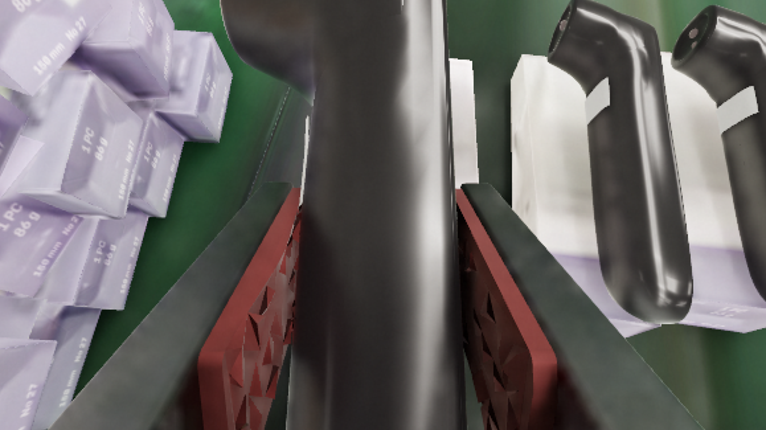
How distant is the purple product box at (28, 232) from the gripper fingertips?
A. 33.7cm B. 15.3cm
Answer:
B. 15.3cm
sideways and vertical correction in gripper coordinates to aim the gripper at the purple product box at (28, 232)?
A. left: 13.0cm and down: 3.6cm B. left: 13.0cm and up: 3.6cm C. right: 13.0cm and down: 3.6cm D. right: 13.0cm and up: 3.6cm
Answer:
A. left: 13.0cm and down: 3.6cm
